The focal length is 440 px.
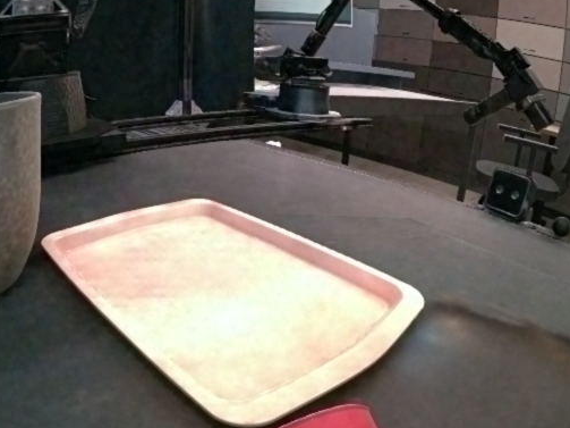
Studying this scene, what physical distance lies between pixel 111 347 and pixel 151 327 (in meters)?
0.023

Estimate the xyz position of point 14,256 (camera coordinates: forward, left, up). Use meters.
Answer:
(0.208, 0.148, -0.021)

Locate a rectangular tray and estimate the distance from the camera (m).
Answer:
(169, 276), 0.253 m

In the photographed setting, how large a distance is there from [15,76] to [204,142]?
0.291m

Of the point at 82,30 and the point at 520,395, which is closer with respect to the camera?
the point at 520,395

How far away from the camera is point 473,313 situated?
0.243 metres

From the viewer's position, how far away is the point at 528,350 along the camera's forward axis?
0.688ft

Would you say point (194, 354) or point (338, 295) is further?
point (338, 295)

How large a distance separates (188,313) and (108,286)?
0.055m

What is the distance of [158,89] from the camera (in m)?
0.791

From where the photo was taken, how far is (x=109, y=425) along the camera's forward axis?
0.143 meters

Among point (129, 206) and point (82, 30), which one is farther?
point (129, 206)

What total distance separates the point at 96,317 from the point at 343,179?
347 mm

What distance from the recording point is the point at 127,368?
175mm

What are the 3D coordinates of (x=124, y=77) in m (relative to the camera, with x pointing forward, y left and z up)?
(0.742, 0.290, 0.255)

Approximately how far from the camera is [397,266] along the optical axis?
297 mm

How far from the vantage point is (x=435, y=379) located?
0.609 ft

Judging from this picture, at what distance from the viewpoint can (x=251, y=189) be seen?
43.7 centimetres
